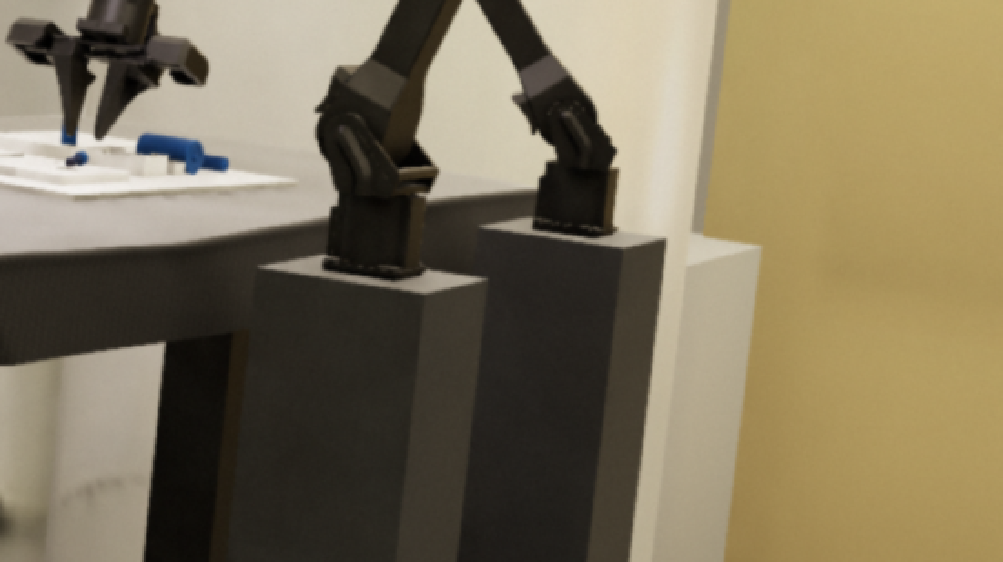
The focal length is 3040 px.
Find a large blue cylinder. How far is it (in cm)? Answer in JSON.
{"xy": [188, 151], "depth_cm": 290.6}
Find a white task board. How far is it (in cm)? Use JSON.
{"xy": [37, 155], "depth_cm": 293.9}
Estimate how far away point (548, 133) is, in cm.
280.2
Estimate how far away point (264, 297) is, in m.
2.345
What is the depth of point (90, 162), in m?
2.874
